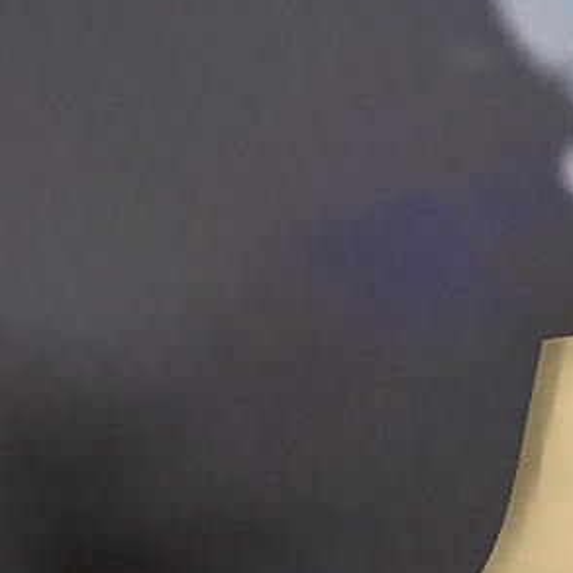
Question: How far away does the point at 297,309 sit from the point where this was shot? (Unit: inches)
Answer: The distance between the lens and the point at 297,309 is 7.4 in.

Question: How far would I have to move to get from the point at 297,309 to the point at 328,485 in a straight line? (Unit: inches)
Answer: The point at 297,309 and the point at 328,485 are 1.0 in apart.

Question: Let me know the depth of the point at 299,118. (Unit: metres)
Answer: The estimated depth of the point at 299,118 from the camera is 0.179 m.

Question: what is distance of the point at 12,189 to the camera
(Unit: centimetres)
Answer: The point at 12,189 lies at roughly 18.5 cm from the camera.

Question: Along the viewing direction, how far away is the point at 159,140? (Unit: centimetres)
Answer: The distance from the camera to the point at 159,140 is 18.1 cm.

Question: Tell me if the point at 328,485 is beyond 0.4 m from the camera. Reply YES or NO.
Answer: NO.

